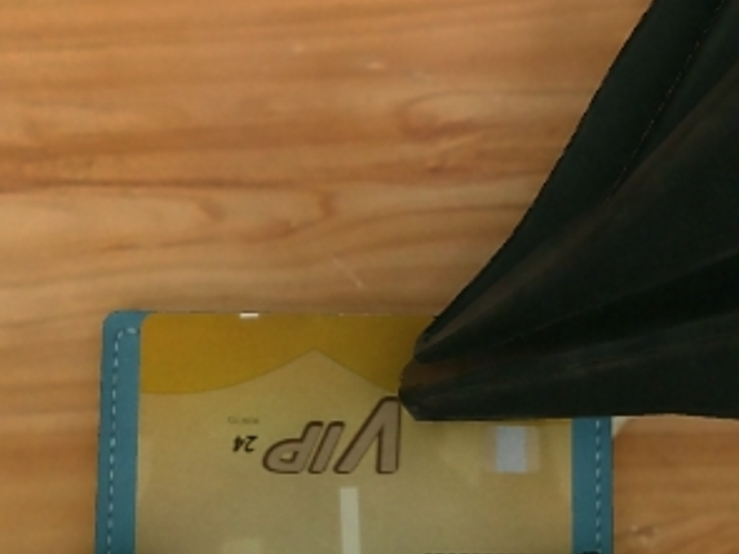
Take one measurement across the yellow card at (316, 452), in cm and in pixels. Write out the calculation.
Physical size ≈ 8.5 cm
Endpoints: (138, 450), (571, 456)
Size in the image = √((571 - 138)² + (456 - 450)²) = 433 px
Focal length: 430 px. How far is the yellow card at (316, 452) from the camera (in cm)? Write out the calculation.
Depth = focal length × physical size / size in the image = 430 × 8.5 / 433 = 8.4 cm
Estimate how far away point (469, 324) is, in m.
0.06
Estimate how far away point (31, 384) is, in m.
0.09
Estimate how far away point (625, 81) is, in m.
0.07
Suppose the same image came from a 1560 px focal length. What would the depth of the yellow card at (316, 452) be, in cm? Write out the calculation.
Depth = focal length × physical size / size in the image = 1560 × 8.5 / 433 = 30.6 cm
